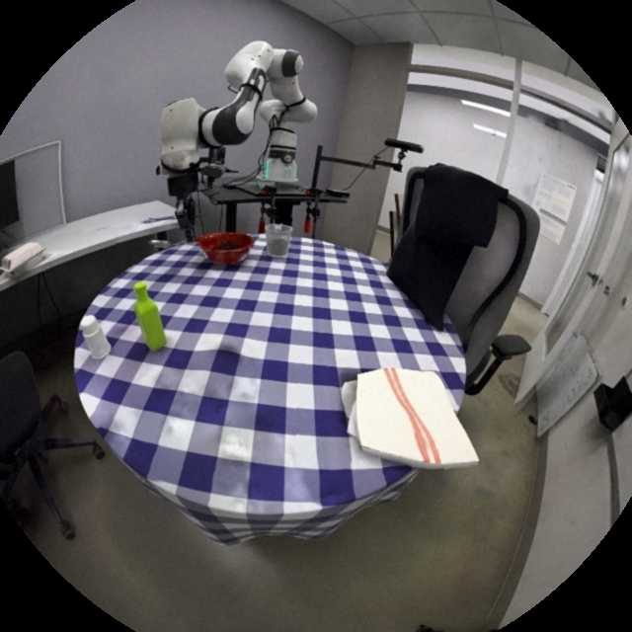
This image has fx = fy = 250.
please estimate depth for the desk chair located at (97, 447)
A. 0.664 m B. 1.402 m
A. 0.664 m
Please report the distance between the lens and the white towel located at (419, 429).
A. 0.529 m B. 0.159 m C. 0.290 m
C. 0.290 m
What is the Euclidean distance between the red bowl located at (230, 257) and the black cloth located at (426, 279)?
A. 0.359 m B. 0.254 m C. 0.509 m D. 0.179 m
C. 0.509 m
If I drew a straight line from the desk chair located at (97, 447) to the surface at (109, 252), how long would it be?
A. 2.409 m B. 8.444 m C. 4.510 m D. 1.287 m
D. 1.287 m
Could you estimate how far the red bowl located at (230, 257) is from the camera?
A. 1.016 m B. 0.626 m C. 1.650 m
B. 0.626 m
